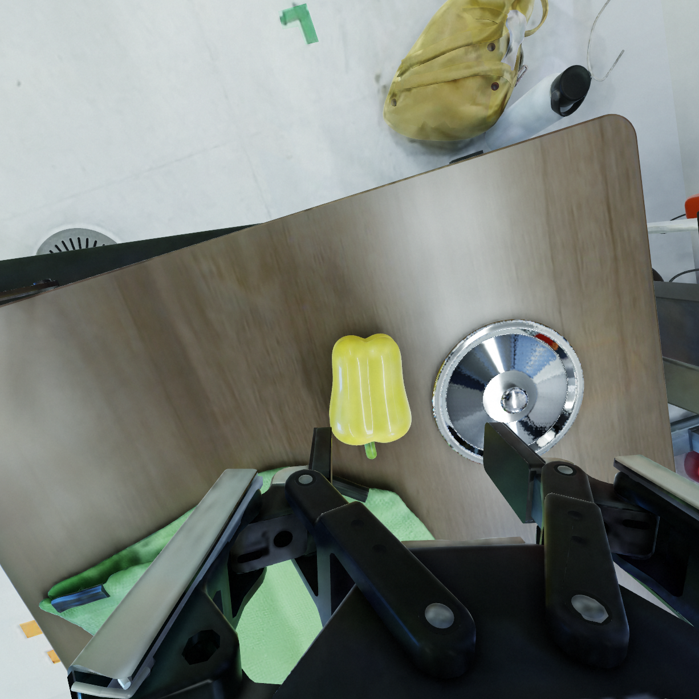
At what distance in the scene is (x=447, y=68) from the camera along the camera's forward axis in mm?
721

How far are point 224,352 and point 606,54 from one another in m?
1.090

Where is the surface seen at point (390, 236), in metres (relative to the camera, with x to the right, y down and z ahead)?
(0.024, -0.064, 0.223)

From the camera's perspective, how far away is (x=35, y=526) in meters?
0.249

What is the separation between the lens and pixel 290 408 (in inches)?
9.53

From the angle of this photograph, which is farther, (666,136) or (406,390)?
(666,136)

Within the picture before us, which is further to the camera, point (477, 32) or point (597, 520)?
point (477, 32)

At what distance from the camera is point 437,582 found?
2.84 inches

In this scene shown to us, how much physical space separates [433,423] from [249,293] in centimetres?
13.9

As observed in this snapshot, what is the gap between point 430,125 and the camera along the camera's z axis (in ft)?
2.600

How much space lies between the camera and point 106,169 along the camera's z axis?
835 millimetres

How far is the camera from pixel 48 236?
0.858 meters

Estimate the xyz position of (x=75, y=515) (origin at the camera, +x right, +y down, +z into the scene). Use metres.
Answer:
(-0.175, 0.106, 0.249)

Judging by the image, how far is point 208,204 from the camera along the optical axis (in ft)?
2.832

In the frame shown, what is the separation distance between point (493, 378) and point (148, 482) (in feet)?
0.743

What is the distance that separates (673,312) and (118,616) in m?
0.535
